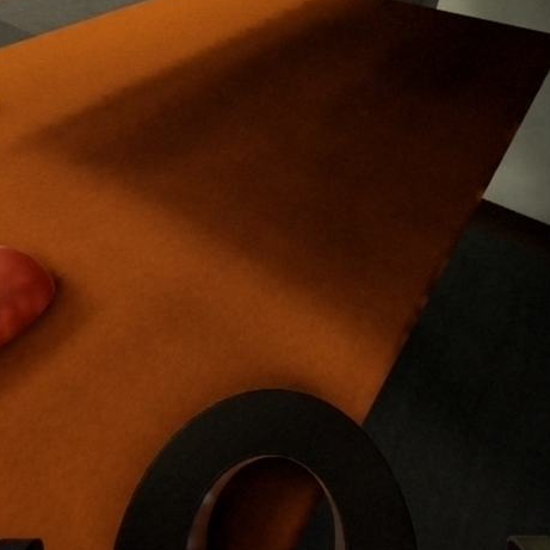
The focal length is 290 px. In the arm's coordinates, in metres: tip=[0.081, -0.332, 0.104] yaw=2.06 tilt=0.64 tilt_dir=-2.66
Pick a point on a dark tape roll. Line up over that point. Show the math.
Dark tape roll: pixel (239, 431)
Spot straight below the gripper: (281, 512)
Gap right in the image ≈ -0.011 m
Gap up in the image ≈ 0.018 m
Image right, in the arm's axes = (cos(yaw), sin(yaw)) = (cos(2.06), sin(2.06)) = (-0.470, 0.883)
Image up, in the arm's axes = (-sin(yaw), cos(yaw)) = (-0.883, -0.470)
Move = gap right × image right + gap up × image up = -0.011 × (-0.470, 0.883) + 0.018 × (-0.883, -0.470) = (-0.011, -0.018) m
New position = tip + move = (0.081, -0.332) + (-0.011, -0.018) = (0.070, -0.350) m
Distance to move = √((-0.011)² + (-0.018)²) = 0.021 m
Lined up before the move (within 0.02 m)? 0.021 ≥ 0.02, so no
